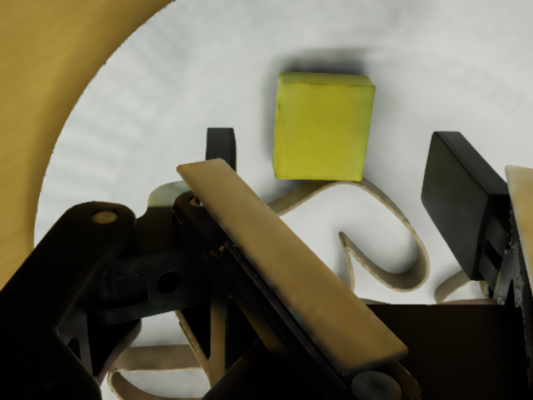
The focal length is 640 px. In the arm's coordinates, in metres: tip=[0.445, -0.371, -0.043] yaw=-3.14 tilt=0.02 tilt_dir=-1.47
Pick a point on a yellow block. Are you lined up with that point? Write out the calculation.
Yellow block: at (306, 107)
Spot straight below the gripper: (311, 126)
Error right in the image ≈ -0.002 m
Error up in the image ≈ 0.006 m
Image right, in the arm's axes = (cos(yaw), sin(yaw)) = (cos(-3.14), sin(-3.14)) = (-1.000, -0.002)
Image up, in the arm's axes = (-sin(yaw), cos(yaw)) = (0.002, -1.000)
Move = error right × image right + error up × image up = -0.002 × (-1.000, -0.002) + 0.006 × (0.002, -1.000) = (0.002, -0.006) m
Goal = tip + move = (0.445, -0.371) + (0.002, -0.006) = (0.447, -0.377) m
Length of the move = √(0.002² + (-0.006)²) = 0.006 m
Lined up (within 0.02 m)? 0.006 < 0.02, so yes
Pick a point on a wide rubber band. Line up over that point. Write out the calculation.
Wide rubber band: at (306, 190)
Spot straight below the gripper: (311, 126)
Error right in the image ≈ 0.001 m
Error up in the image ≈ -0.024 m
Image right, in the arm's axes = (cos(yaw), sin(yaw)) = (cos(-3.14), sin(-3.14)) = (-1.000, -0.002)
Image up, in the arm's axes = (-sin(yaw), cos(yaw)) = (0.002, -1.000)
Move = error right × image right + error up × image up = 0.001 × (-1.000, -0.002) + (-0.024) × (0.002, -1.000) = (-0.001, 0.024) m
Goal = tip + move = (0.445, -0.371) + (-0.001, 0.024) = (0.444, -0.347) m
Length of the move = √((-0.001)² + 0.024²) = 0.024 m
Lined up before the move (within 0.02 m)? 0.024 ≥ 0.02, so no
